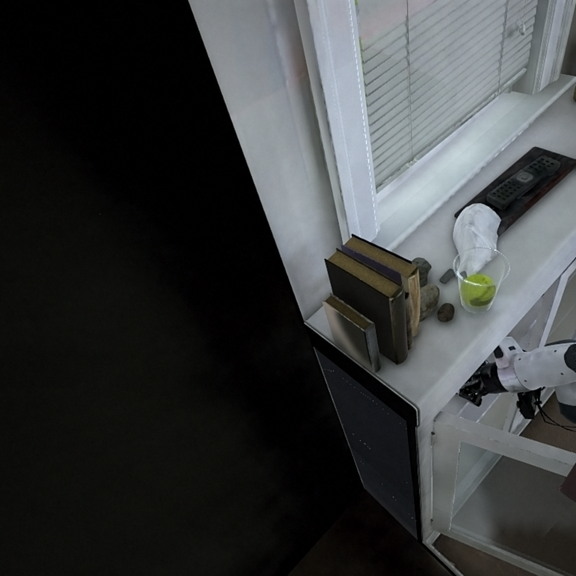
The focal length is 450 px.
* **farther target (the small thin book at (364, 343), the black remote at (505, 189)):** the black remote
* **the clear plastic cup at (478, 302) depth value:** 85.0 cm
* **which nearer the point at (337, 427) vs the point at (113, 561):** the point at (113, 561)
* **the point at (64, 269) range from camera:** 55.9 cm
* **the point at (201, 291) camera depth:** 72.9 cm
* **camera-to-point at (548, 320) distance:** 120.5 cm
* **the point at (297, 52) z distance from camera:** 63.4 cm
